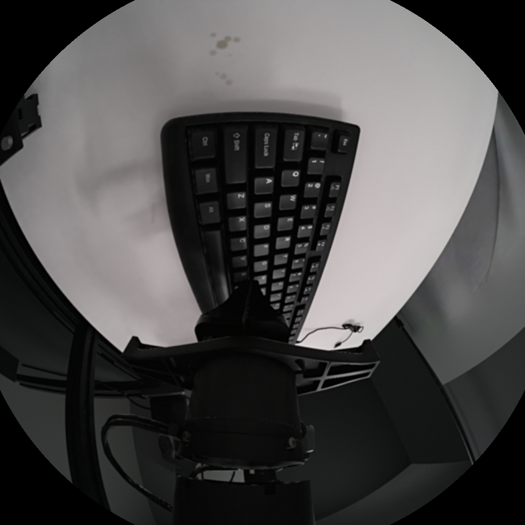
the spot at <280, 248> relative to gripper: 2.5 cm to the right, 4.1 cm up, 0.8 cm forward.
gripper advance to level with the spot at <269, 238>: 1.4 cm.
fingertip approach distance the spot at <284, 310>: 4.2 cm.
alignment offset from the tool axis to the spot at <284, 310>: 3.8 cm to the right, 5.8 cm down.
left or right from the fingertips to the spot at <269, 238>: Right.
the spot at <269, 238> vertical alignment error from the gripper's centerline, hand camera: 4.8 cm up.
